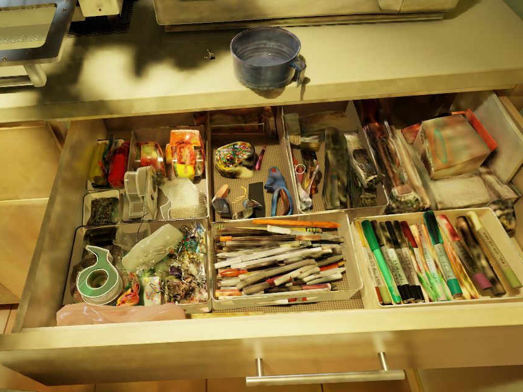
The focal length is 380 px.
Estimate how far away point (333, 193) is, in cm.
67.0
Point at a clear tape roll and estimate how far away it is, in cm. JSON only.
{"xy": [130, 176], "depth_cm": 67.6}
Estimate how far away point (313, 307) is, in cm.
58.7
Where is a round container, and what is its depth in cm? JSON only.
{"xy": [270, 62], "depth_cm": 63.2}
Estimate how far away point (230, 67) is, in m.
0.639
